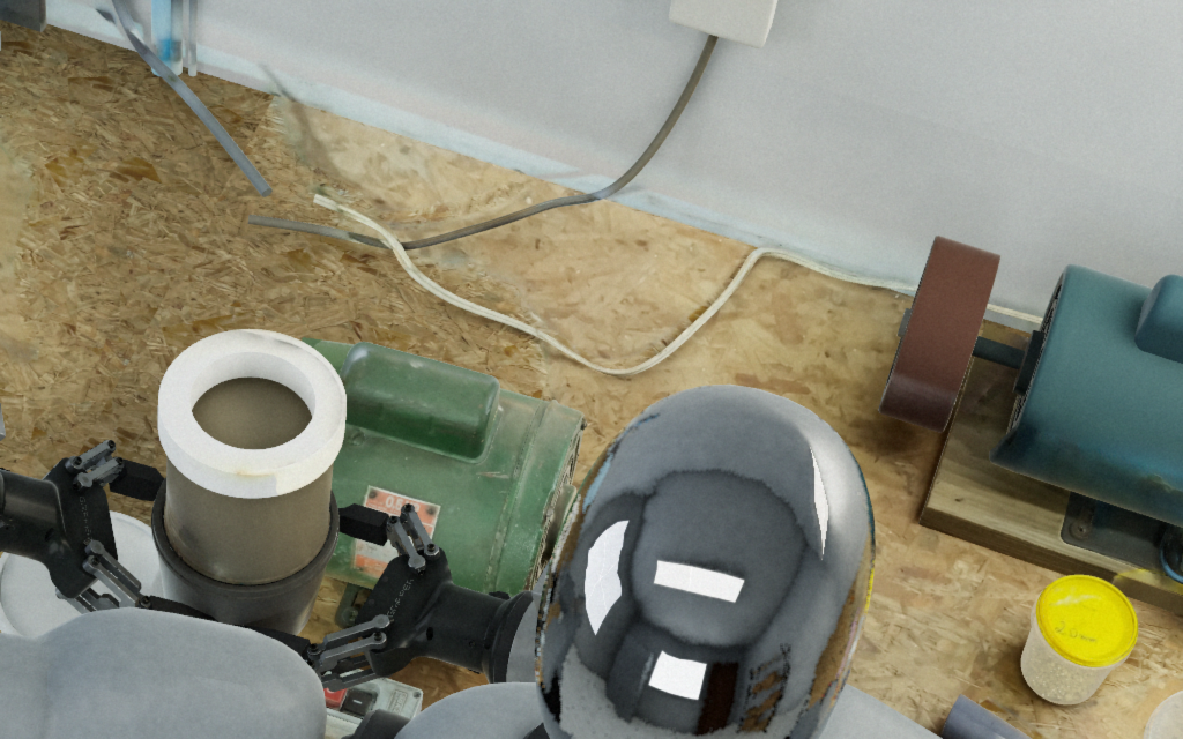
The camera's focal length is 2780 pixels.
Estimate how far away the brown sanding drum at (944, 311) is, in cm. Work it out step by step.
Physical size ≈ 14.3 cm
Edge pixels: (909, 423), (966, 243)
Size in pixels = √((966 − 909)² + (423 − 243)²) = 189 px
Distance from the camera = focal length × physical size / size in pixels = 2780 × 14.3 / 189 = 210.3 cm
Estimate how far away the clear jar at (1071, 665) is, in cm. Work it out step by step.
Physical size ≈ 6.3 cm
Edge pixels: (1028, 637), (1100, 684)
Size in pixels = √((1100 − 1028)² + (684 − 637)²) = 86 px
Distance from the camera = focal length × physical size / size in pixels = 2780 × 6.3 / 86 = 203.7 cm
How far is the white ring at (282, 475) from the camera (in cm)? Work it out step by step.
Physical size ≈ 11.3 cm
Edge pixels: (158, 413), (346, 413)
Size in pixels = 346 − 158 = 188 px
Distance from the camera = focal length × physical size / size in pixels = 2780 × 11.3 / 188 = 167.1 cm
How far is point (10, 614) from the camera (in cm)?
187.7
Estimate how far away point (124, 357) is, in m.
2.171
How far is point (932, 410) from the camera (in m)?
2.093
